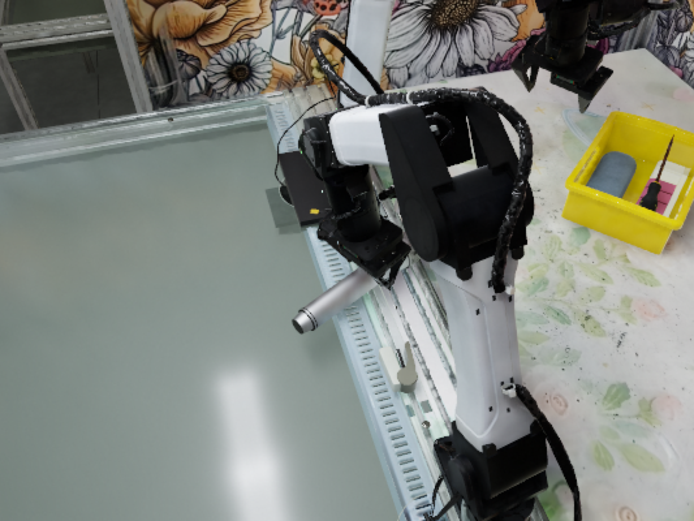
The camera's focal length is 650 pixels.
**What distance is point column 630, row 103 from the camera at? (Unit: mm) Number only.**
1270

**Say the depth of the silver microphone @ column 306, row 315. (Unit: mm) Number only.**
875

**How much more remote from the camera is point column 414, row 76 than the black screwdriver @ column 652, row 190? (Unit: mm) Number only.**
364

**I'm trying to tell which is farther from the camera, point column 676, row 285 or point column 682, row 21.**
point column 682, row 21

